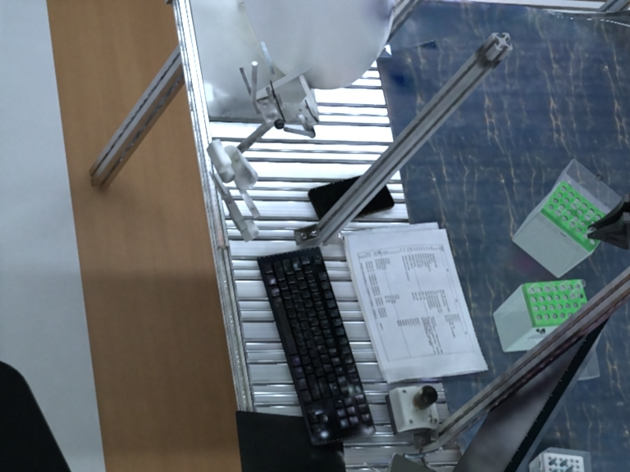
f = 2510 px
range to point 118,194: 17.4 feet
depth of the black keyboard seen at 332,362: 14.5 feet
lens-to-point 236,18 distance: 15.4 feet
camera-to-stop switch box seen at 419,405 distance: 14.5 feet
the white printed papers seen at 394,300 depth estimate: 15.0 feet
lens-to-point 534,169 distance: 15.8 feet
direct distance the white printed papers seen at 394,300–the stop switch box seen at 419,405: 0.8 feet
